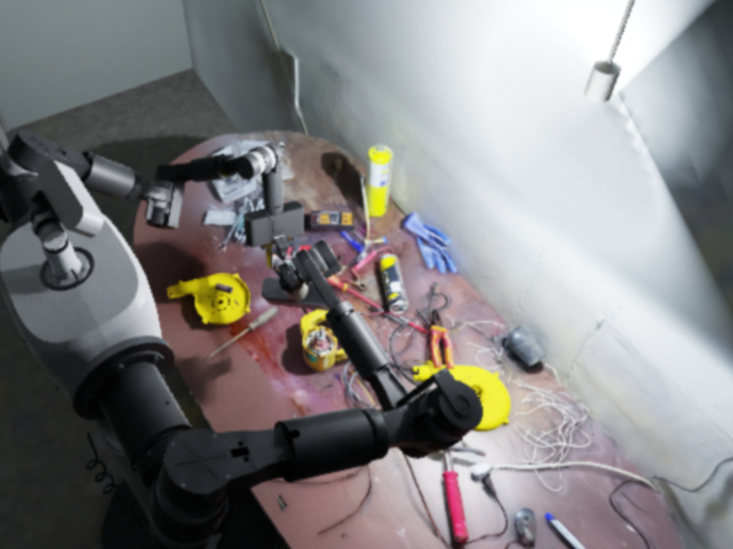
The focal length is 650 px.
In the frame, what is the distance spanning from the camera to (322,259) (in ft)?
3.93

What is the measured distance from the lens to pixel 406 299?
1.77m

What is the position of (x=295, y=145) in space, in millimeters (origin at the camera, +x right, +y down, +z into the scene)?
(-239, -439, 2171)

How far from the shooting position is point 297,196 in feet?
6.66

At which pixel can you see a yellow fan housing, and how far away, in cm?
(211, 315), 172.7 cm

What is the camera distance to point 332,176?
2.09m

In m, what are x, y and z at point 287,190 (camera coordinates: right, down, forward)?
(-0.253, -0.267, 2.044)

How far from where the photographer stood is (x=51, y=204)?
0.91 m

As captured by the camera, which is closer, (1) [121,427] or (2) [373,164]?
(1) [121,427]

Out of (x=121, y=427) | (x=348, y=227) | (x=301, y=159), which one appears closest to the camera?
(x=121, y=427)

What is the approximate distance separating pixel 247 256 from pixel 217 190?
0.29 metres

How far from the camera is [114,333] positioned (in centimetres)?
97.8

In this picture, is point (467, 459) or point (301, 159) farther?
point (301, 159)

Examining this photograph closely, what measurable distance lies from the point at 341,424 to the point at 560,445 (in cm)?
80.8

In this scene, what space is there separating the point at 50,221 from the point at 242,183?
115.6 centimetres

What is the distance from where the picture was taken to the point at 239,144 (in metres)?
2.17

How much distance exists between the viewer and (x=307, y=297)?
135.3 cm

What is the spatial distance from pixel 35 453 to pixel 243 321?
1.10 meters
